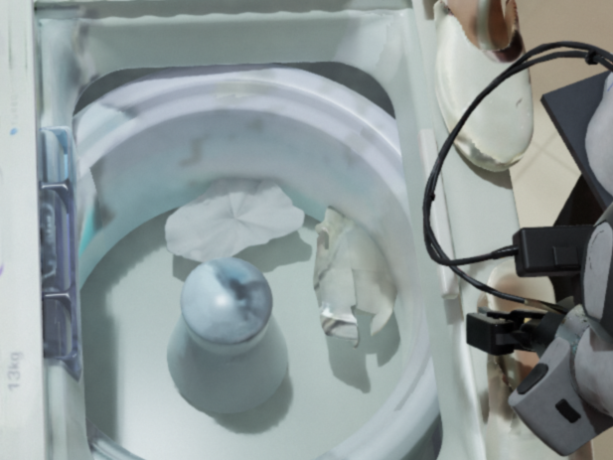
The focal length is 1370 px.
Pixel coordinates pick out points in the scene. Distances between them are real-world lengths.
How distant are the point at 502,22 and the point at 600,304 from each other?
516mm

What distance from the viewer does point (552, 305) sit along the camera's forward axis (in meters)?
1.109

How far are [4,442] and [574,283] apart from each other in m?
0.506

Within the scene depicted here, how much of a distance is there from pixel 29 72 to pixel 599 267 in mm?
633

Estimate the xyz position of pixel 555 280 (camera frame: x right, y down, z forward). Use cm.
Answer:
(30.7, 6.3, 171.4)

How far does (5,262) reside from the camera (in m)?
1.257

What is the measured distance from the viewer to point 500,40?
141.9cm

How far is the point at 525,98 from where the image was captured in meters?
1.377

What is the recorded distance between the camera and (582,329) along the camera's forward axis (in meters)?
1.051

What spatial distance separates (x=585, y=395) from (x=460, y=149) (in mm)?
396

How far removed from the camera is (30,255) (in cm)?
126.9

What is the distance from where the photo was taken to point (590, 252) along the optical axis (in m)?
1.003

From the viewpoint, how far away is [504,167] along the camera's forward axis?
1.372 meters

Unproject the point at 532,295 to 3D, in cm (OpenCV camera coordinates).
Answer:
(20.8, 6.1, 128.1)

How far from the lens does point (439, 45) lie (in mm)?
1403

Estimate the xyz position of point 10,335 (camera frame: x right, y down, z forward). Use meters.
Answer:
(-0.269, 0.096, 1.230)
